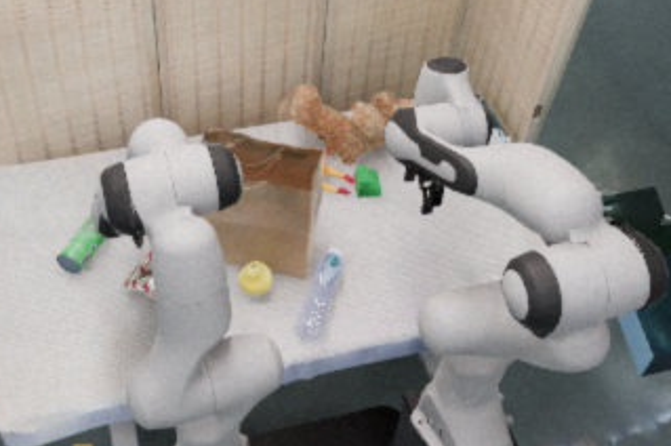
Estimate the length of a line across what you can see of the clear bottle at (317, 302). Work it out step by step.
Actual size ≈ 21.4 cm
Edge pixels: (305, 340), (334, 252)
Apparent size = √((334 − 305)² + (340 − 252)²) = 93 px
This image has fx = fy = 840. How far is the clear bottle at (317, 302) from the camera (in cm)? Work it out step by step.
Distance = focal length × actual size ÷ apparent size = 840 × 21.4 ÷ 93 = 193.3 cm
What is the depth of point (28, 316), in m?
1.831
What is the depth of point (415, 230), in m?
2.015
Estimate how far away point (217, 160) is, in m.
1.233
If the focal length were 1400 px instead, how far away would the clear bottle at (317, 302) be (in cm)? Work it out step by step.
Distance = focal length × actual size ÷ apparent size = 1400 × 21.4 ÷ 93 = 322.2 cm
